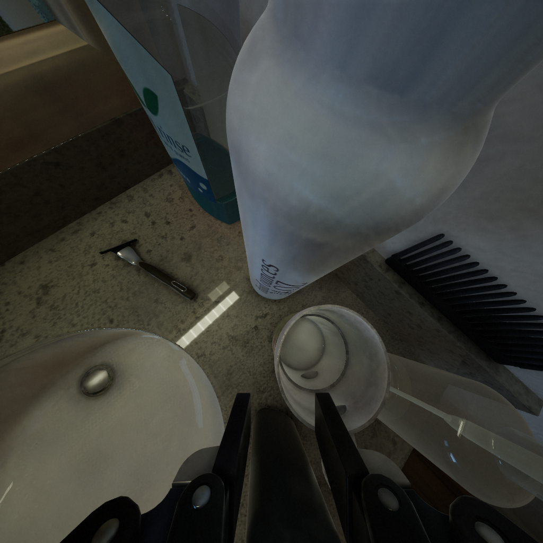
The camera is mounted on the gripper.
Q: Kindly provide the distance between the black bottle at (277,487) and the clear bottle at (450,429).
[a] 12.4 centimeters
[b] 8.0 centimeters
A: a
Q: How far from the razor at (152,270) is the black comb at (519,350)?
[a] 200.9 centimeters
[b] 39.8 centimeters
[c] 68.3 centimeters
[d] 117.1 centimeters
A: b
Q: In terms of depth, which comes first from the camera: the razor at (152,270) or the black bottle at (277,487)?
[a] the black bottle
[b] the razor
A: a
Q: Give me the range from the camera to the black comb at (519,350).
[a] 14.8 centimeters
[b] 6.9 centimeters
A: a
